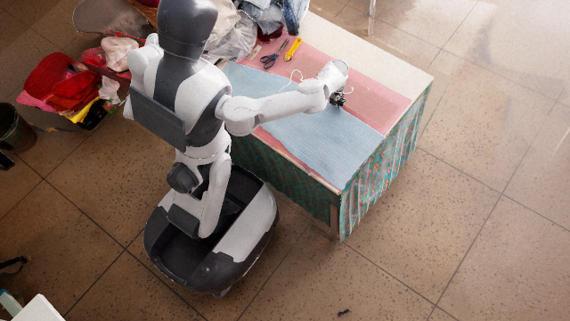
(1) Need to know how much deeper the red cloths seen at column 63, row 91 is than the navy blue handled scissors seen at column 276, row 54.
Solution: Compared with the navy blue handled scissors seen at column 276, row 54, the red cloths seen at column 63, row 91 are farther from the lens by 0.53 m.
(2) Tell which is farther away: the spot at pixel column 169, row 2 or the dark red cloth seen at column 264, row 36.
Solution: Comparing the dark red cloth seen at column 264, row 36 and the spot at pixel column 169, row 2, the more distant object is the dark red cloth seen at column 264, row 36.
(3) From the camera's viewpoint, is the spot at pixel column 102, row 170 closer in than the spot at pixel column 330, row 154?
Solution: Nope
(4) Distance of the spot at pixel column 295, row 13 from the lens?
Solution: The camera depth at the spot at pixel column 295, row 13 is 2.35 m.
(5) What's the camera depth reading for the spot at pixel column 550, row 191?
Solution: From the lens, the spot at pixel column 550, row 191 is about 2.68 m away.
(6) Range to the spot at pixel column 181, row 84?
Solution: Seen from the camera, the spot at pixel column 181, row 84 lies at a depth of 1.57 m.
(7) Estimate the true distance between the dark red cloth seen at column 264, row 36 and the navy blue handled scissors seen at column 276, row 54.
Solution: As the crow flies, the dark red cloth seen at column 264, row 36 to the navy blue handled scissors seen at column 276, row 54 is 0.12 m.
(8) Camera distance of the spot at pixel column 197, row 61?
Solution: The camera depth at the spot at pixel column 197, row 61 is 1.61 m.
